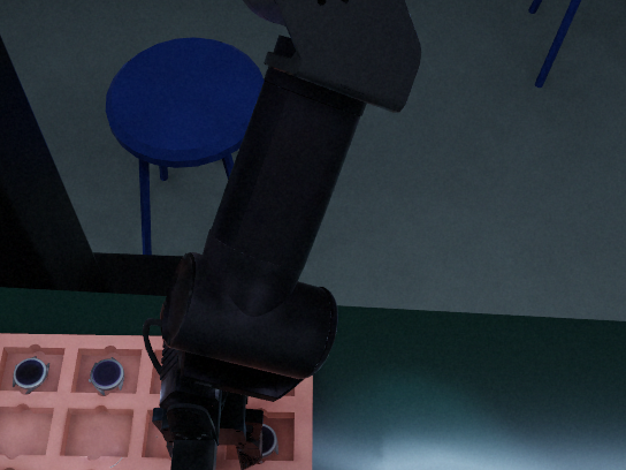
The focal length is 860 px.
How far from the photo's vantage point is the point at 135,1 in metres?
2.495

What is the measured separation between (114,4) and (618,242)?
59.92 inches

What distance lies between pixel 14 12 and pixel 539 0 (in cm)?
147.8

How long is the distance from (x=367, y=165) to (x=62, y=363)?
4.147ft

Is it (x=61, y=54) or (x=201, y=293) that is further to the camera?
(x=61, y=54)

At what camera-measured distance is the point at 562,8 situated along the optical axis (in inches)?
96.49

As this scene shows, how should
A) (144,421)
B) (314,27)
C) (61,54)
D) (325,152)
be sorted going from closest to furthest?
(314,27) → (325,152) → (144,421) → (61,54)

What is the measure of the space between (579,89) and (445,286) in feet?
2.284

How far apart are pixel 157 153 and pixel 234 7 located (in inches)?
39.43

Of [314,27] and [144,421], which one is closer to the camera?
[314,27]

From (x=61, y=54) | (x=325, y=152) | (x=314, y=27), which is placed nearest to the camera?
(x=314, y=27)

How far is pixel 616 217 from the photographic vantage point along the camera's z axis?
81.81 inches

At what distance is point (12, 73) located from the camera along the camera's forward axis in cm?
115.6

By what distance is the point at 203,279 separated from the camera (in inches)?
24.38

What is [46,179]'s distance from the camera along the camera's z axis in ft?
4.284

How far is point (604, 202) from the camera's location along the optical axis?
210.1 cm

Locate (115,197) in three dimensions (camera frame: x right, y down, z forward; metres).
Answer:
(-0.494, -0.094, 2.120)

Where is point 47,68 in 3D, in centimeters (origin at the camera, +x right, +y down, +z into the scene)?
(-73.7, -46.2, 235.8)

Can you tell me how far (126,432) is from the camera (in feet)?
3.270

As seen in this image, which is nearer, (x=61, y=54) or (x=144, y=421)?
(x=144, y=421)

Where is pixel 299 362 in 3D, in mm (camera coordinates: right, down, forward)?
(-10, 97, 652)

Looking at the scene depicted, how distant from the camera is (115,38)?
2.416 metres

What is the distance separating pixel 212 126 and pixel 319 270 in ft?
1.689
